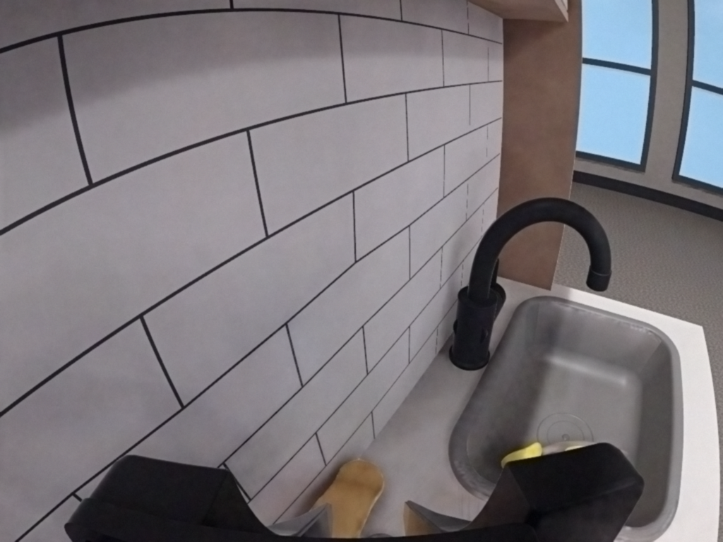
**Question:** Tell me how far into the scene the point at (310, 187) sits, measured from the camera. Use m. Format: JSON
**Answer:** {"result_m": 0.133}

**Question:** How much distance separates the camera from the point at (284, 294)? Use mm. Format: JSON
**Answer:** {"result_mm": 136}

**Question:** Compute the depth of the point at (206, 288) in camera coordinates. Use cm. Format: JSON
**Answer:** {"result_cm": 10.5}

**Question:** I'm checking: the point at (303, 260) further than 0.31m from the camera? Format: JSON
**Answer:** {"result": false}

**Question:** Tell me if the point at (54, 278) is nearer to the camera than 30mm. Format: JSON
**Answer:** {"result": false}

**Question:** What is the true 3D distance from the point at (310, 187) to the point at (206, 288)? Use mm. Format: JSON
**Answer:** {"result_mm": 53}

